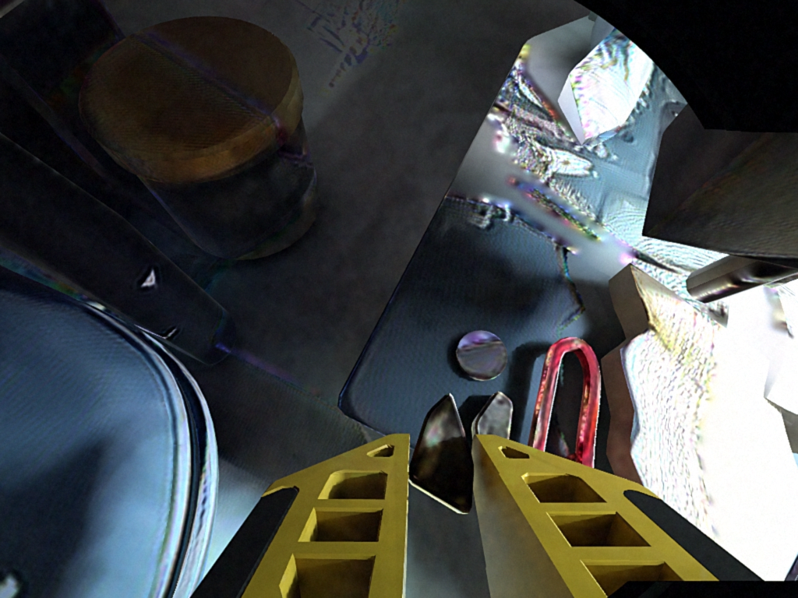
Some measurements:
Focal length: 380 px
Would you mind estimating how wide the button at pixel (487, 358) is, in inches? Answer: Approximately 0.8 inches.
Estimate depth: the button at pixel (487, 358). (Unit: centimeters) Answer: Approximately 15.6 centimeters.
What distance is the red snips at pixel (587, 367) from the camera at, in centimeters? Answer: Approximately 14.8 centimeters.
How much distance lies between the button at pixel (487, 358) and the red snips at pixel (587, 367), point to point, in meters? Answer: Approximately 0.038 meters.
